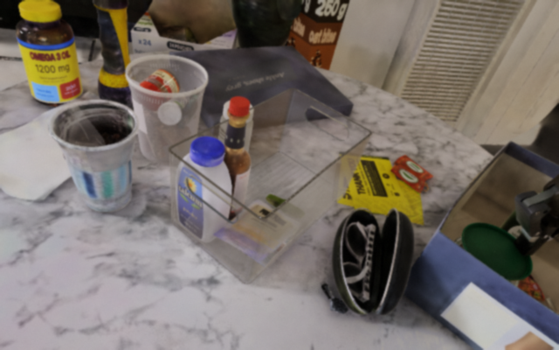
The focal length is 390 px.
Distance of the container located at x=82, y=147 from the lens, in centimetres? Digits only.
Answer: 43.4
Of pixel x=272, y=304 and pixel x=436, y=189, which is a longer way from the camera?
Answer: pixel x=436, y=189
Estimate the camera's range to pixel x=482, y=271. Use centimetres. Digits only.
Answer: 42.6
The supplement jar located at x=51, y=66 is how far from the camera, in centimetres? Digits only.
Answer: 62.8
